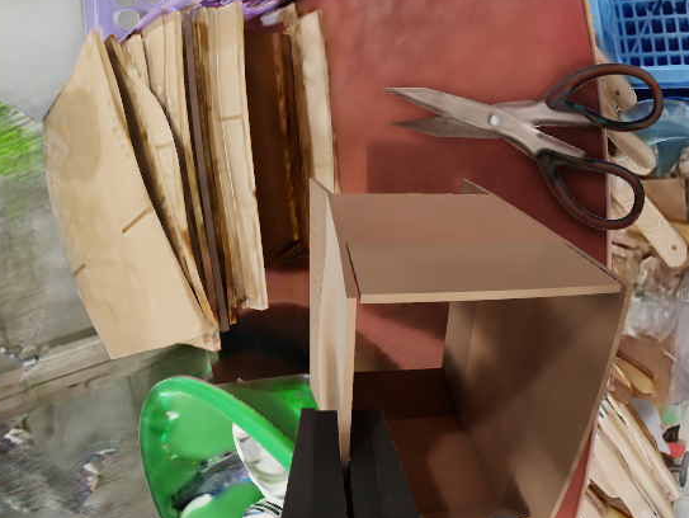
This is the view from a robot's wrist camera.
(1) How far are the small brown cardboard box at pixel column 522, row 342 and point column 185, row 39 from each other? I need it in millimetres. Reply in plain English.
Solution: roughly 269 millimetres
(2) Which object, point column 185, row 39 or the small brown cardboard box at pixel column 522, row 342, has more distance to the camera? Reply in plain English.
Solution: Point column 185, row 39.
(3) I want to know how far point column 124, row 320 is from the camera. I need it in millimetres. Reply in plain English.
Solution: Looks like 327 millimetres.
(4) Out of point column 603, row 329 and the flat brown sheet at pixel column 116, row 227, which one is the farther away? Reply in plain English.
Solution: The flat brown sheet at pixel column 116, row 227 is more distant.
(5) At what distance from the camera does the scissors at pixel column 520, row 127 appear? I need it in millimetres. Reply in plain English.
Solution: It's about 278 millimetres away.
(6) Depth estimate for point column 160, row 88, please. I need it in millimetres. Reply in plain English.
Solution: Approximately 280 millimetres.
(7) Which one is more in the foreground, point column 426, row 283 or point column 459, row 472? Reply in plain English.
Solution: The nearer one is point column 426, row 283.
